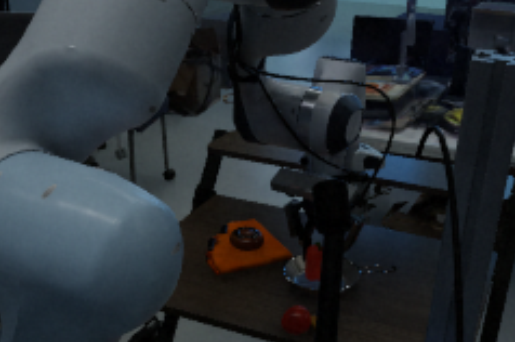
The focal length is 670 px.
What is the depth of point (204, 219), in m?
1.414
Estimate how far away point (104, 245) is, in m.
0.404
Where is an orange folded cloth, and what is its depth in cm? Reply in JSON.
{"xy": [219, 260], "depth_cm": 122.3}
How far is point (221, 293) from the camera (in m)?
1.156
